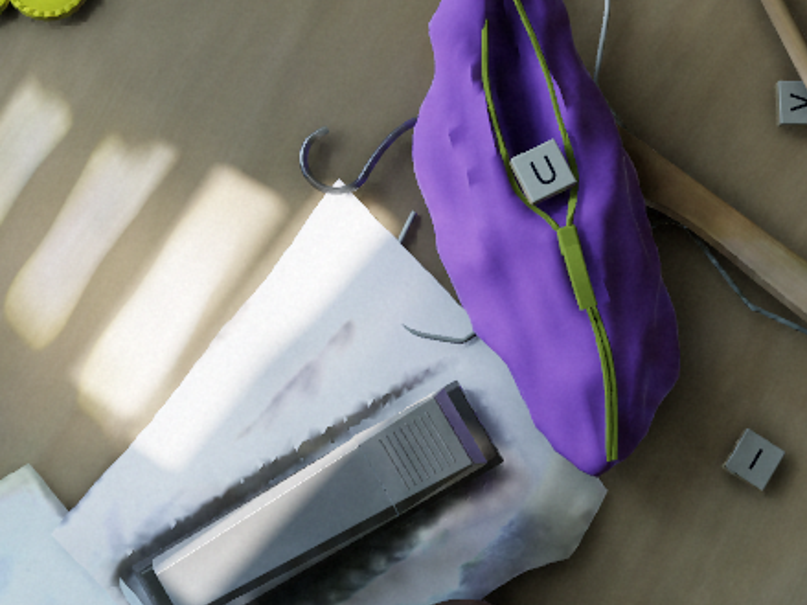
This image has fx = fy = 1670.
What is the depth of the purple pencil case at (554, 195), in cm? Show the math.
Real span ≈ 8.5 cm
Edges: (436, 244), (632, 163)
Apparent span = √((632 − 436)² + (244 − 163)²) = 212 px
Depth = focal length × real span ÷ apparent span = 1670 × 8.5 ÷ 212 = 67.0 cm
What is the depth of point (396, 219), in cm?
67.0
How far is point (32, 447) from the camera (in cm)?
63.5
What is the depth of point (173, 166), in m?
0.658
